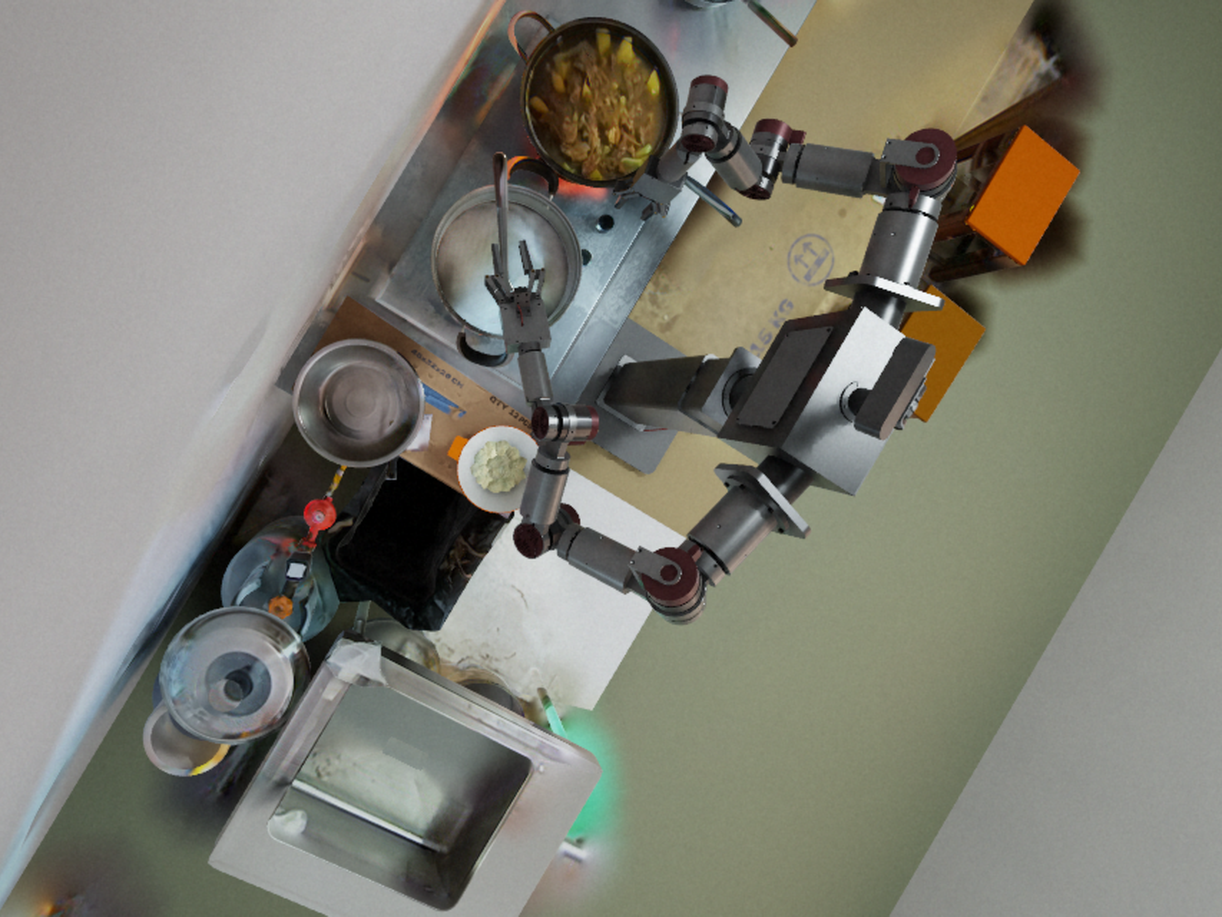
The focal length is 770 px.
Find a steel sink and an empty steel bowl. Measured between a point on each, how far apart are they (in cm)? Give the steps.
Steel sink: pixel (460, 762), depth ≈ 208.2 cm
Empty steel bowl: pixel (383, 389), depth ≈ 172.7 cm
Difference in the image plane ≈ 99.2 cm
Depth difference = 208.2 - 172.7 = 35.5 cm
Total distance = sqrt(difference in the image plane^2 + depth difference^2) = sqrt(99.2^2 + 35.5^2) = 105.4 cm
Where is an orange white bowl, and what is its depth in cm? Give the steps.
Position in the image: (464, 462)
Edges: (475, 505), (500, 425)
Size in the image = sqrt((500 - 475)^2 + (505 - 425)^2) = 84 px
True size ≈ 19.0 cm
Distance = focal length * true size / size in the image = 770 * 19.0 / 84 = 174.2 cm
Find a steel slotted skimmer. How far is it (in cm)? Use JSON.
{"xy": [502, 176], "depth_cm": 146.1}
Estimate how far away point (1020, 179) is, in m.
2.365
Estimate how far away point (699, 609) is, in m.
1.322
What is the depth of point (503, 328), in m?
1.378
